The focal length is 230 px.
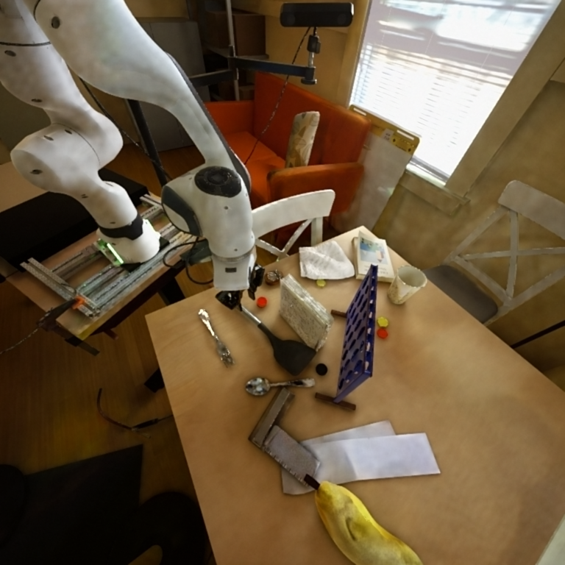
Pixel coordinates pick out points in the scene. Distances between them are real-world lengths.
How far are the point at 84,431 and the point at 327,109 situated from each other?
94.24 inches

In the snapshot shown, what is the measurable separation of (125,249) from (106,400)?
96.1cm

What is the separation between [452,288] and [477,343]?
21.47 inches

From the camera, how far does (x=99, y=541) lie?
0.912 meters

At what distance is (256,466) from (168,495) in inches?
32.63

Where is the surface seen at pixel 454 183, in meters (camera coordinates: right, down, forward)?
(0.938, -0.540, 1.264)

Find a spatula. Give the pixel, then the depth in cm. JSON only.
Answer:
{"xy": [293, 353], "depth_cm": 62.1}

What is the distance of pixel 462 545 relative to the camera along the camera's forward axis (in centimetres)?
44.0

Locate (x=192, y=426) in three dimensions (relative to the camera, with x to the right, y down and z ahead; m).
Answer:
(-0.208, 0.332, 0.534)

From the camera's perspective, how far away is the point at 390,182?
1537mm

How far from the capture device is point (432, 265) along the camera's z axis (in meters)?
1.588

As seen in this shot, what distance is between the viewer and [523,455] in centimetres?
53.2

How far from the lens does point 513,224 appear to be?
102.5 centimetres

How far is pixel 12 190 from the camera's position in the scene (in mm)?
1058

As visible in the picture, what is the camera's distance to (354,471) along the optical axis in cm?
49.6

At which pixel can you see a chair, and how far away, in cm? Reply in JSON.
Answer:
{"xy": [471, 298], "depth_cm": 112.2}

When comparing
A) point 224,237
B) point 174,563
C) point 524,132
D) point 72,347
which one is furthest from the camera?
point 72,347

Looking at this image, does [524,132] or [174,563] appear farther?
[524,132]

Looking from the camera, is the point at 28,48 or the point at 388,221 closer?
the point at 28,48
